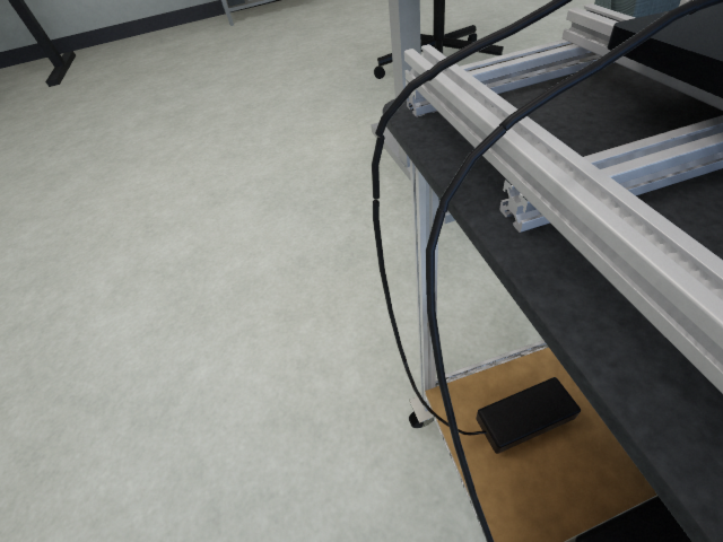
The range from the camera to the surface at x=407, y=167 is 131 centimeters.
The surface at x=681, y=224 appears at a camera distance of 18 centimeters.
Measured in 3D, the distance from the surface at x=624, y=307 to the surface at x=681, y=224 is 6 centimeters.
